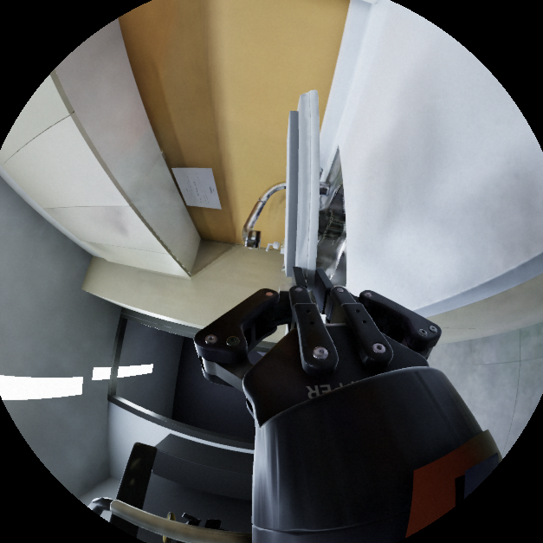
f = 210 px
In the real scene, the spot at pixel [458, 198] and the sink faucet at [250, 239] are separated by 55 centimetres, point to point.
In the real scene, the grey rectangular slab at [303, 158] and the spot at pixel [79, 289] are separated by 200 centimetres, point to point.
In the real scene, the spot at pixel [477, 347] and the spot at pixel [199, 229] are separated by 175 centimetres, point to point.
In the real scene, the spot at pixel [439, 167] and the spot at pixel [433, 240] are separated by 7 centimetres, point to point.
